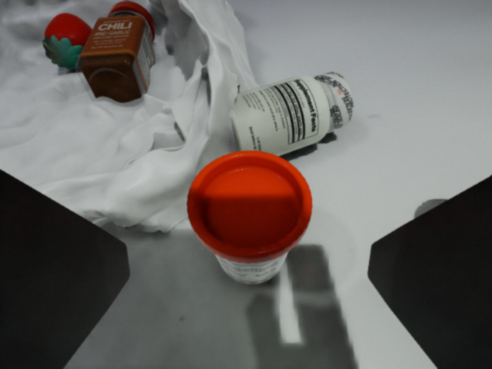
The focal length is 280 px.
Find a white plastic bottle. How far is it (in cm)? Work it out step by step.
Location: (297, 105)
Edges: (270, 83), (290, 152)
Apparent size = √((290 - 270)² + (152 - 83)²) = 72 px
Actual size ≈ 4.5 cm
Distance = focal length · actual size / apparent size = 280 · 4.5 / 72 = 17.5 cm
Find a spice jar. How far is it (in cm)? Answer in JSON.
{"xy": [106, 52], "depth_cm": 20.6}
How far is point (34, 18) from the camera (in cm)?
26.9
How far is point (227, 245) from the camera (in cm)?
10.1
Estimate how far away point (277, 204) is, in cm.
11.9
